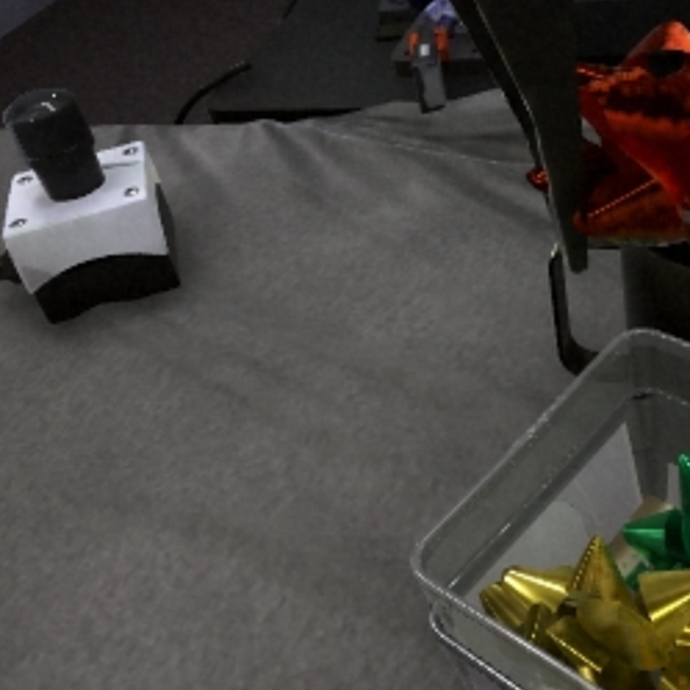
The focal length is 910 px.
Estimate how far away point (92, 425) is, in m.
0.42
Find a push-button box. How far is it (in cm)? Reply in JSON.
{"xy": [106, 239], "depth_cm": 46.2}
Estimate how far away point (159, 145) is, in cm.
63.7
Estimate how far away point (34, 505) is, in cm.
38.3
